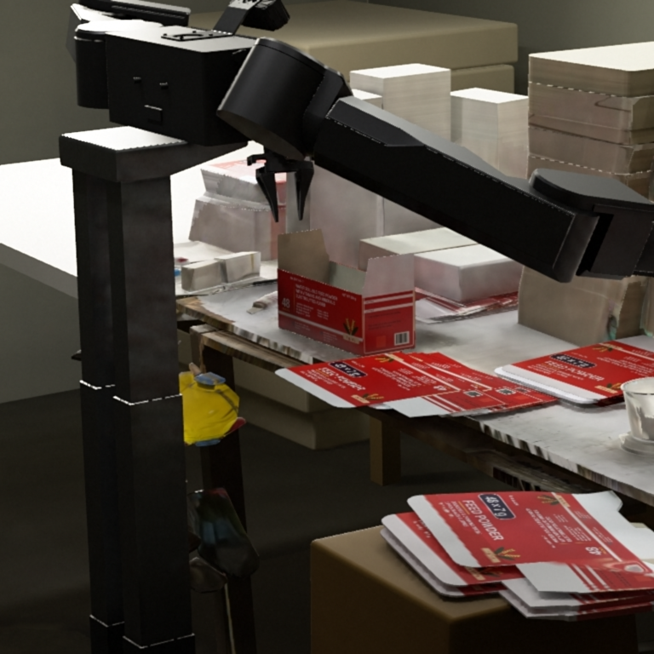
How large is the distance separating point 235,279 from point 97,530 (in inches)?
32.63

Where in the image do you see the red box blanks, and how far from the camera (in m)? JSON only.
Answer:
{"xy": [598, 553], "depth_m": 2.572}

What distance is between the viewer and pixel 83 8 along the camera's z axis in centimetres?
349.2

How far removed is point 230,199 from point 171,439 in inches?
44.23

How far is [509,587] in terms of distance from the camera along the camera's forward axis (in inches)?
98.30

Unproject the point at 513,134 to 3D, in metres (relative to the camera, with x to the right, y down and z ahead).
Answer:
(0.305, -0.314, 3.842)

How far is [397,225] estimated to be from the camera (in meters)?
3.86

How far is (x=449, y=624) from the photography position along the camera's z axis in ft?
8.05

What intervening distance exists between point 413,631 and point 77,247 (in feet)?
2.54

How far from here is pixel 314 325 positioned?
3.45 m

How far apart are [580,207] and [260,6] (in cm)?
55.0

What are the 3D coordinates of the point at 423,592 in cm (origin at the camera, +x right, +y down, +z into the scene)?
(10.4, 28.4, 252.8)

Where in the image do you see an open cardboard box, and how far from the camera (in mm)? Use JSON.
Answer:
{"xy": [384, 295], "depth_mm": 3354}

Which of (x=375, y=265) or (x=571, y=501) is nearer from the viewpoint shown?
(x=571, y=501)

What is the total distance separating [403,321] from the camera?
11.091ft

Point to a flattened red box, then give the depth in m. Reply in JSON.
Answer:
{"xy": [336, 380], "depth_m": 3.207}

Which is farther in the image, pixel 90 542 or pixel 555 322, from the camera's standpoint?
pixel 555 322

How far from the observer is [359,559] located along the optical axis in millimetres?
2637

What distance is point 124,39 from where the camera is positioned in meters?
3.01

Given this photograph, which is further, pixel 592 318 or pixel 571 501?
pixel 592 318
